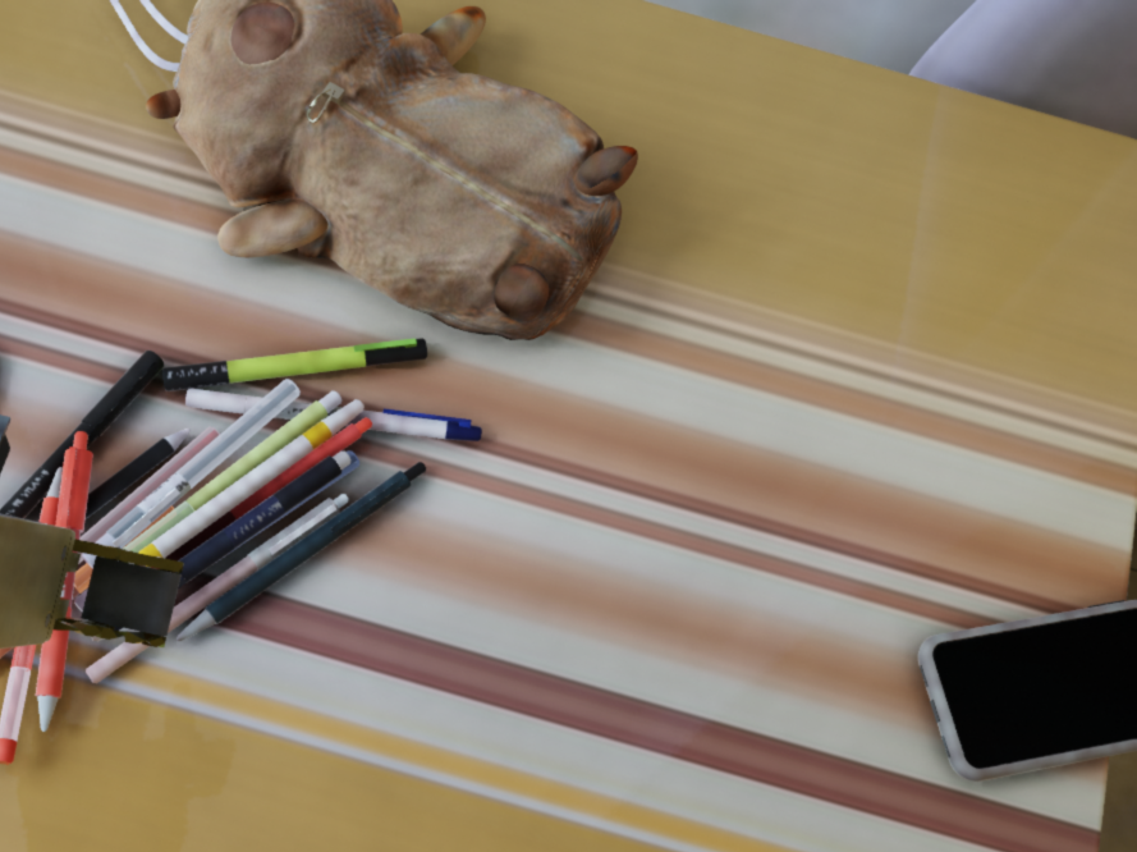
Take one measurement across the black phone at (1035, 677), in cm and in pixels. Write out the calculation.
Real size ≈ 7.5 cm
Endpoints: (1025, 619), (1052, 767)
Size in the image = √((1052 − 1025)² + (767 − 619)²) = 150 px
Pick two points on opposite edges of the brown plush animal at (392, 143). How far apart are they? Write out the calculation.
Real size ≈ 25.9 cm
Endpoints: (162, 68), (621, 218)
Size in the image = √((621 − 162)² + (218 − 68)²) = 483 px
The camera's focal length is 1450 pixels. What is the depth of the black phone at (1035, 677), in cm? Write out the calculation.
Distance from the camera = focal length × real size ÷ size in the image = 1450 × 7.5 ÷ 150 = 72.5 cm
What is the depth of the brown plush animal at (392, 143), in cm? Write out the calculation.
Distance from the camera = focal length × real size ÷ size in the image = 1450 × 25.9 ÷ 483 = 77.8 cm
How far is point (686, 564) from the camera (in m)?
0.74
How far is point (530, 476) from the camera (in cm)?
75.0
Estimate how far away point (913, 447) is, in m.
0.78
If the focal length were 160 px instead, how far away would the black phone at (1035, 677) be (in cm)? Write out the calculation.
Distance from the camera = focal length × real size ÷ size in the image = 160 × 7.5 ÷ 150 = 8.0 cm
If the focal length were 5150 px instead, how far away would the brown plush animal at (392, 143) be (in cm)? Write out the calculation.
Distance from the camera = focal length × real size ÷ size in the image = 5150 × 25.9 ÷ 483 = 276.2 cm
